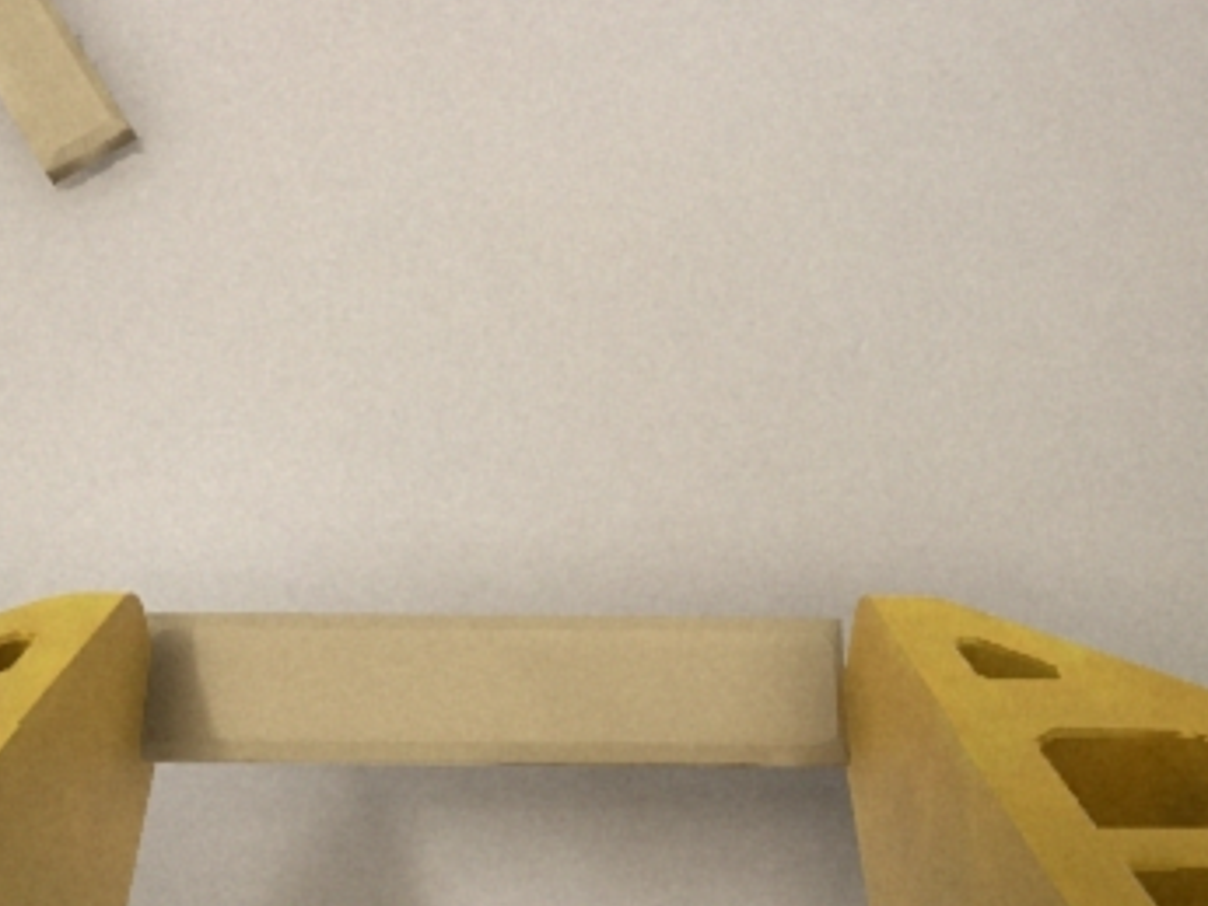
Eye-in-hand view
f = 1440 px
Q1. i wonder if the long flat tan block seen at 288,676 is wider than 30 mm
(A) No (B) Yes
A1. A

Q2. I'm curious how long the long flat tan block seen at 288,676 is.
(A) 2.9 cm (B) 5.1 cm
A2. B

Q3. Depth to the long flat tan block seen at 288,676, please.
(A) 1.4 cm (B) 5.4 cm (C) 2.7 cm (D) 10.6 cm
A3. D

